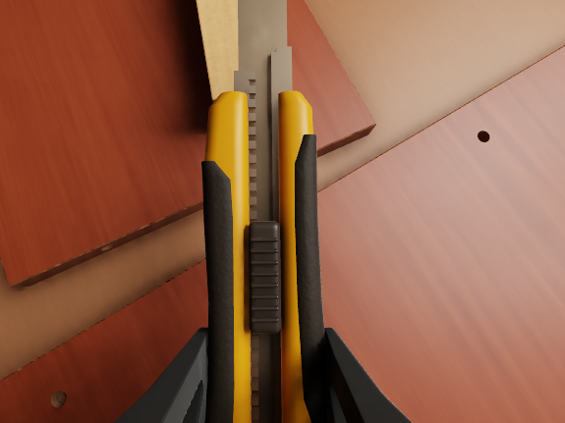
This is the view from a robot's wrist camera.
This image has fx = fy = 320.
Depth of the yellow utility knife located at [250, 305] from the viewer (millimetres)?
97

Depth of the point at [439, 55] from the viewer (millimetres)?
239

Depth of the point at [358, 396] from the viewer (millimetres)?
72

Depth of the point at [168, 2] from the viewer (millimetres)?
213

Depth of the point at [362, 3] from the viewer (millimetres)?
243

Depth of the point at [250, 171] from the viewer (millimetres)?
105

